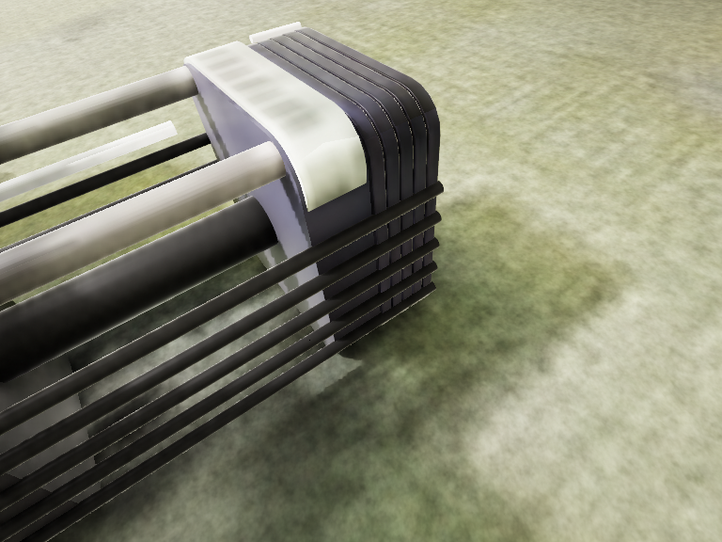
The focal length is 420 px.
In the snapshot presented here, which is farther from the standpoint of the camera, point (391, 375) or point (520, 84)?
point (520, 84)

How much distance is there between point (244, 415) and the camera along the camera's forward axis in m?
0.272

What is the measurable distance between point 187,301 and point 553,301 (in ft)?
0.932

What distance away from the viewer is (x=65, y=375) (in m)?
0.289

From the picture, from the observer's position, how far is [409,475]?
9.45 inches

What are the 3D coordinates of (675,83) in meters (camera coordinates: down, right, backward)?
(-0.225, 0.376, -0.503)

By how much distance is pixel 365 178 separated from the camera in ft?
0.645

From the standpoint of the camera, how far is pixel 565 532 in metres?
0.216

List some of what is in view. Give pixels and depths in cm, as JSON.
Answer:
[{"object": "dumbbell", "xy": [316, 125], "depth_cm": 17.9}]

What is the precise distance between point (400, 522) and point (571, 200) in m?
0.304

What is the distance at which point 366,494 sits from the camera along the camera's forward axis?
0.235 metres

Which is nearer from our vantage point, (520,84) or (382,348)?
(382,348)

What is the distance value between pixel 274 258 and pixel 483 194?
21.2 cm

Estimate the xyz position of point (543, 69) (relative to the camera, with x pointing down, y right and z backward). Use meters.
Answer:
(-0.266, 0.242, -0.555)

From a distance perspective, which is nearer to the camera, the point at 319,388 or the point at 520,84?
the point at 319,388

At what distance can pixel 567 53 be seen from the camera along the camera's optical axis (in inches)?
22.86

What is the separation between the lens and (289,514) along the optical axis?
0.762ft

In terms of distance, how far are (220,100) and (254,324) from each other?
0.114 m
